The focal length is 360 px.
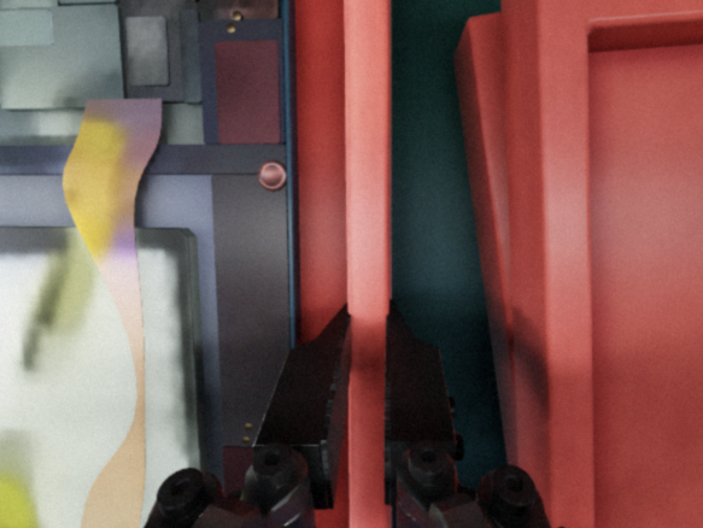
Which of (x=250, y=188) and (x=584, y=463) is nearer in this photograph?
(x=584, y=463)

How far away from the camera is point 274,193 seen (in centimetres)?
11.9

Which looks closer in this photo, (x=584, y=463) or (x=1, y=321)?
(x=584, y=463)

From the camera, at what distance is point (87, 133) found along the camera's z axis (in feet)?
0.414

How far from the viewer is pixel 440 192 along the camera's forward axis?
14.6 cm

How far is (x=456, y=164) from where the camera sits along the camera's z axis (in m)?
0.144

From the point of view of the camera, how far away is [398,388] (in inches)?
3.03

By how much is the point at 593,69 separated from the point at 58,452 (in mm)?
219

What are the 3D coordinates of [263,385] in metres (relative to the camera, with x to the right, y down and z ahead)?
(-0.029, 0.041, 0.128)

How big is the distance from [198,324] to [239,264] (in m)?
0.027

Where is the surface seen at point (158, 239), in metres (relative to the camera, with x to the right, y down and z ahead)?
(-0.062, -0.008, 0.126)

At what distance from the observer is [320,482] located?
7.2 cm

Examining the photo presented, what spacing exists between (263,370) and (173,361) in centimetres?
3.1

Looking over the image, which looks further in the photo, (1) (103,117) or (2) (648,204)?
(1) (103,117)

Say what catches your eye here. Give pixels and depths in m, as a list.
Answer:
- red tray (476,84): 0.113 m

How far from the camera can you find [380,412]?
111 millimetres

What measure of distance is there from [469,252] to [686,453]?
0.097 meters

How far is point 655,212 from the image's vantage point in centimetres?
9.8
